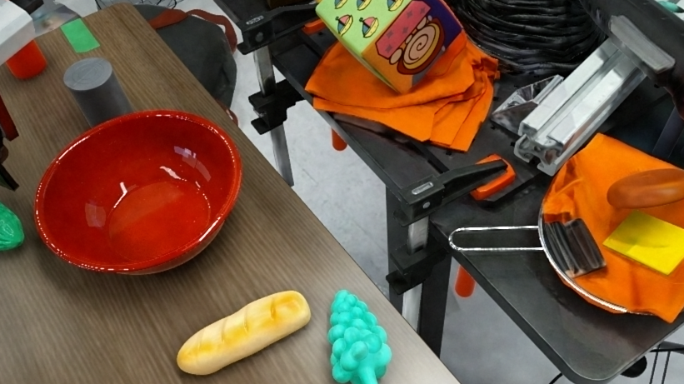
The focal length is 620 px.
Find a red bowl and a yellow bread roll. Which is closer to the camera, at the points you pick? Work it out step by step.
Red bowl: at (159, 221), depth ≈ 51.9 cm
Yellow bread roll: at (260, 327), depth ≈ 44.0 cm
Depths: 44.0 < 51.9
Closer: yellow bread roll
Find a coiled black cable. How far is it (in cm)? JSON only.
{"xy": [526, 19], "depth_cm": 56.4}
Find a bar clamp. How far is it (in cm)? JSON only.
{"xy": [419, 206], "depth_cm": 46.7}
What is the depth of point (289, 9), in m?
0.606
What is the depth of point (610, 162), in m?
0.496
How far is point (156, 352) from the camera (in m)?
0.457
